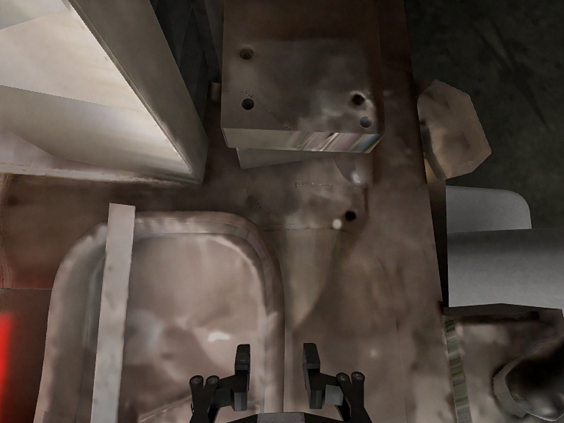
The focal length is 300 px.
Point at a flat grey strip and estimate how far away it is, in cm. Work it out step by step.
Location: (115, 250)
Edge pixels: (99, 312), (126, 315)
Apparent size = √((126 - 99)² + (315 - 312)²) = 27 px
Actual size ≈ 1.7 cm
Depth = focal length × actual size / apparent size = 300 × 1.7 / 27 = 18.9 cm
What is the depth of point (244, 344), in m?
0.19
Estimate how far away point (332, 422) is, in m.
0.13
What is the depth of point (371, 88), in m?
0.21
